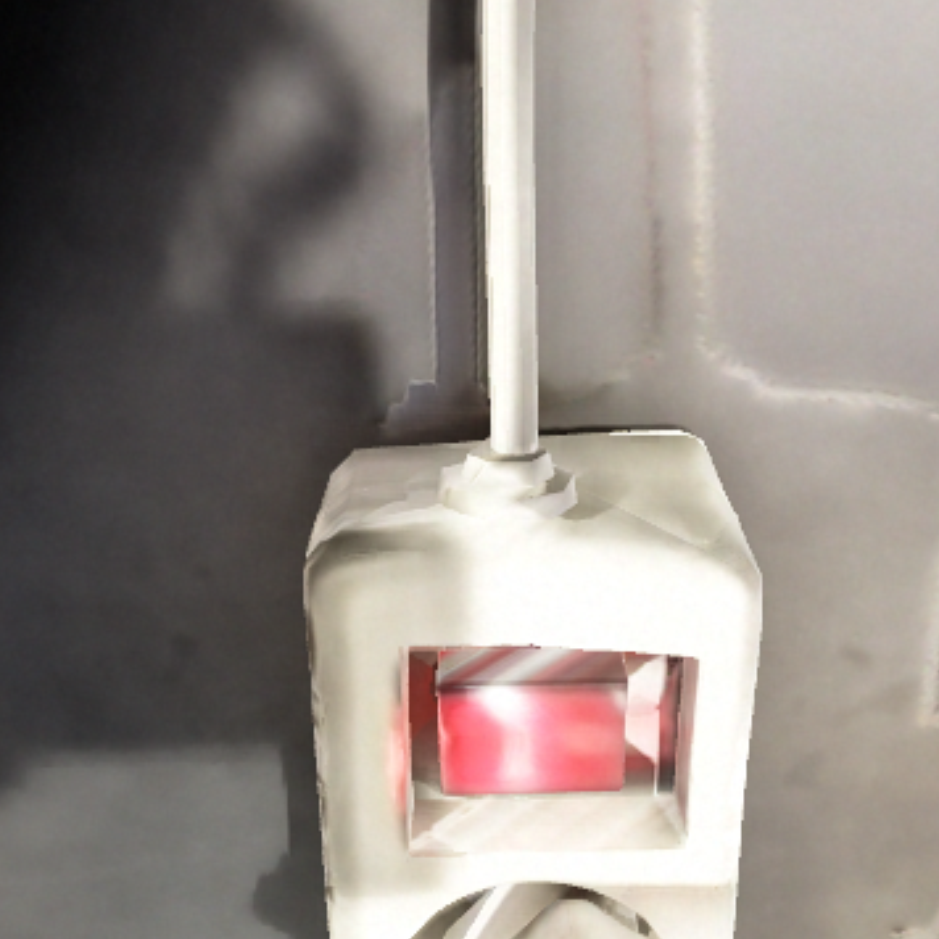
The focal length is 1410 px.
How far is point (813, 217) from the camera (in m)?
0.190
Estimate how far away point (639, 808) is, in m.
0.191
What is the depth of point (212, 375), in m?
0.195
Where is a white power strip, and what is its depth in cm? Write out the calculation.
Location: (484, 710)
Endpoints: (311, 687), (753, 687)
Size in pixels = 753 - 311 = 442 px
Actual size ≈ 5.4 cm
Depth = focal length × actual size / size in pixels = 1410 × 5.4 / 442 = 17.2 cm
